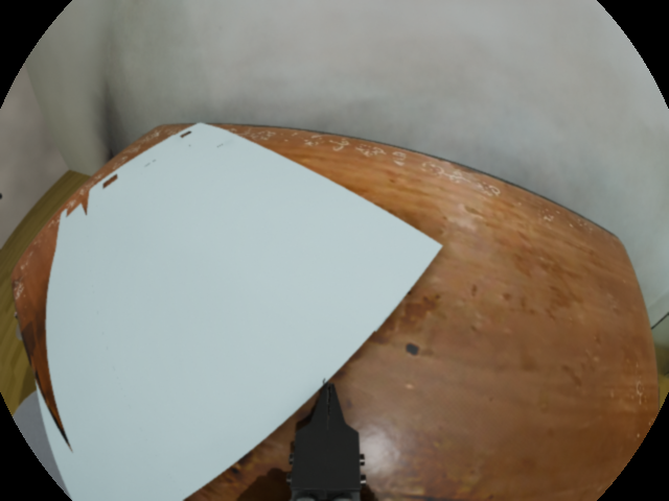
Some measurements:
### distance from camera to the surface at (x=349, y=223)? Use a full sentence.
The estimated depth of the surface at (x=349, y=223) from the camera is 18.2 cm.

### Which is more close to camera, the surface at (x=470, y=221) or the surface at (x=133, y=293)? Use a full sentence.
Comparing how far the surface at (x=470, y=221) and the surface at (x=133, y=293) are from the camera, the nearer is the surface at (x=133, y=293).

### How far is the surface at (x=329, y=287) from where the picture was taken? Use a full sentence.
Relative to the camera, the surface at (x=329, y=287) sits at a depth of 14.8 cm.

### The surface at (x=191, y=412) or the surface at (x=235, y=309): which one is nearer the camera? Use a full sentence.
When the surface at (x=191, y=412) and the surface at (x=235, y=309) are compared by distance to the camera, the closer is the surface at (x=191, y=412).

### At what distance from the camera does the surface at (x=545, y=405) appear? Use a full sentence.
From where the picture was taken, the surface at (x=545, y=405) is about 9.7 cm away.

